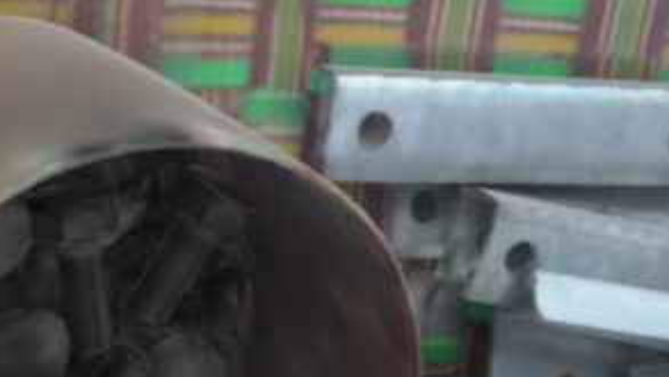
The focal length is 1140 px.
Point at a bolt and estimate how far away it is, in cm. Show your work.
Location: (197, 193)
Edges: (139, 319), (228, 179)
Size in pixels = sqrt((228 - 139)**2 + (319 - 179)**2) = 166 px
True size ~ 3.8 cm
Distance from the camera = focal length * true size / size in pixels = 1140 * 3.8 / 166 = 26.1 cm
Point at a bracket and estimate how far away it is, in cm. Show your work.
Location: (336, 135)
Edges: (509, 182), (515, 75)
Size in pixels = sqrt((515 - 509)**2 + (182 - 75)**2) = 107 px
True size ~ 3.3 cm
Distance from the camera = focal length * true size / size in pixels = 1140 * 3.3 / 107 = 35.2 cm
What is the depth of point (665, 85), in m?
0.368
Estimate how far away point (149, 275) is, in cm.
26.0
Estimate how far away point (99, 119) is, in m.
0.192
